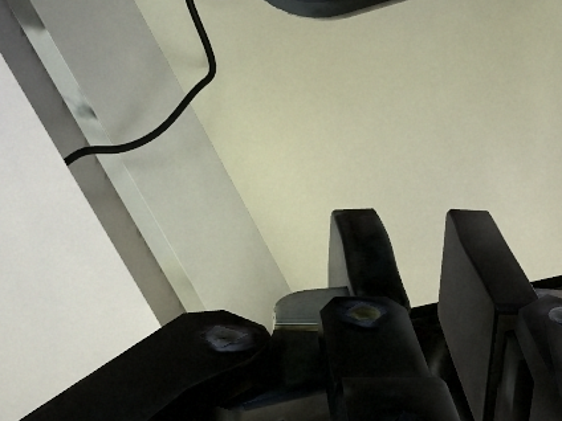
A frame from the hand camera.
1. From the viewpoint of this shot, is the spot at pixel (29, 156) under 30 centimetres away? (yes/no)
yes
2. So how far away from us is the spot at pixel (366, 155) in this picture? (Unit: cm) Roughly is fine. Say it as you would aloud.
seventy-six centimetres
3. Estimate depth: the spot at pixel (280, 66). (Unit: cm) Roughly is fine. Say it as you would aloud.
seventy-five centimetres
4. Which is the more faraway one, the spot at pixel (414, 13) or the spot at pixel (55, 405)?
the spot at pixel (414, 13)
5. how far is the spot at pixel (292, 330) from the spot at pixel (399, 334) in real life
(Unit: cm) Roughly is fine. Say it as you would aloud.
two centimetres
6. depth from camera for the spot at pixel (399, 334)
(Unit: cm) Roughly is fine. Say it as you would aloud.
twelve centimetres
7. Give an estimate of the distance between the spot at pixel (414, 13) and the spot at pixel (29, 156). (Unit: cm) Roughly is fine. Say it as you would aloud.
fifty centimetres
